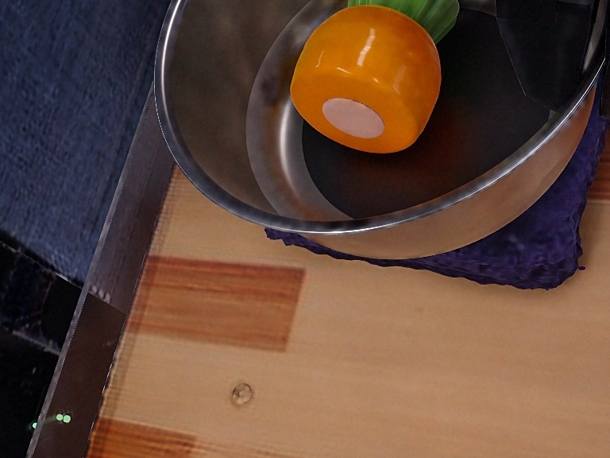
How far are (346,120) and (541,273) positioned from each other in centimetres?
7.4

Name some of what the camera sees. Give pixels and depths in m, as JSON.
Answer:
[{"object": "orange vegetable", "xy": [341, 70], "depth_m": 0.228}]

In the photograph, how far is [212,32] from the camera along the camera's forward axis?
258 mm

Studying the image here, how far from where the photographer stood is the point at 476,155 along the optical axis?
24.9 cm

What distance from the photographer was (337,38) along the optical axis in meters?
0.23

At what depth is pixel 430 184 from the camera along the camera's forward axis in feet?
0.82

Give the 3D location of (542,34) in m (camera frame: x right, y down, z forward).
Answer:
(0.048, -0.039, 0.189)

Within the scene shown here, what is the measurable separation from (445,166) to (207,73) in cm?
6.9

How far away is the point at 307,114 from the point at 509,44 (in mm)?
71

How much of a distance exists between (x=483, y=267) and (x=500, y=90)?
53 millimetres

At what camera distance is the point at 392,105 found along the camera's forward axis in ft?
0.76

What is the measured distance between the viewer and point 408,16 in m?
0.24

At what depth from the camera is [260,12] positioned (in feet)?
0.88

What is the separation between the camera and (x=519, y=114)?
0.818 feet

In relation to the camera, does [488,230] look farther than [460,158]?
No

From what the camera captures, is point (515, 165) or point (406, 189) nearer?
point (515, 165)

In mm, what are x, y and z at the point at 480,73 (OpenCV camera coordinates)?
(49, -43, 259)

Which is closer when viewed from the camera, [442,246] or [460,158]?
[442,246]
